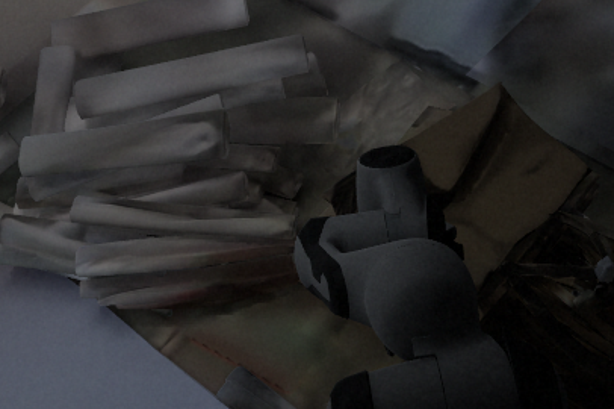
<question>Give me a length estimate for the rolled white strip at (220, 67). Tell me briefly.</question>
<answer>0.40 m or so.</answer>
<question>Report the depth value at the rolled white strip at (220, 67). Tell me briefly.</question>
<answer>Depth: 2.12 m.</answer>
